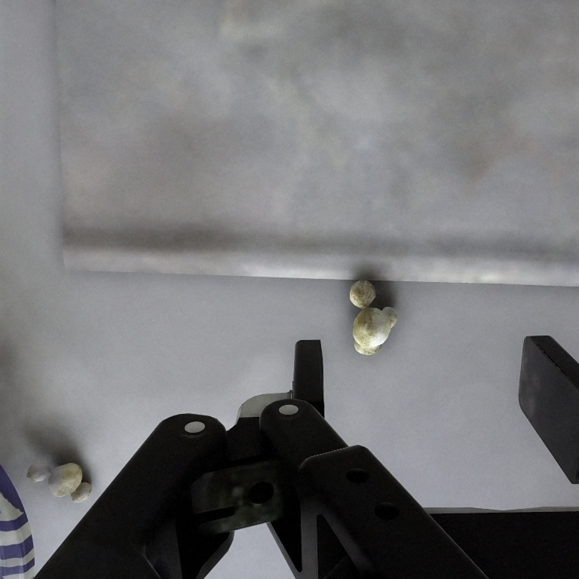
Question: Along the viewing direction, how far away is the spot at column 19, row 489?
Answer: 23.4 centimetres.

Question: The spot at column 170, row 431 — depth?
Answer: 11.2 centimetres.

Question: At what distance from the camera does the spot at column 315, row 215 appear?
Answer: 19.7 centimetres.

